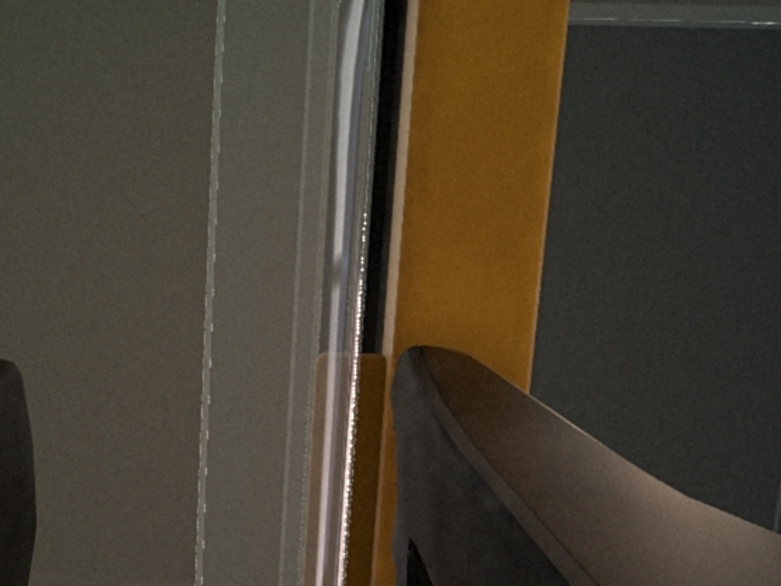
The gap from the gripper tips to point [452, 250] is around 0.023 m.
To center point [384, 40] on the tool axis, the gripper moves 0.025 m right and 0.015 m down.
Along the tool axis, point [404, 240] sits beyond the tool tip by 0.011 m.
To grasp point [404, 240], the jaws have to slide right.
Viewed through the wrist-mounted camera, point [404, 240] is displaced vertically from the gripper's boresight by 0.010 m up.
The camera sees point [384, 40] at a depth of 0.219 m.
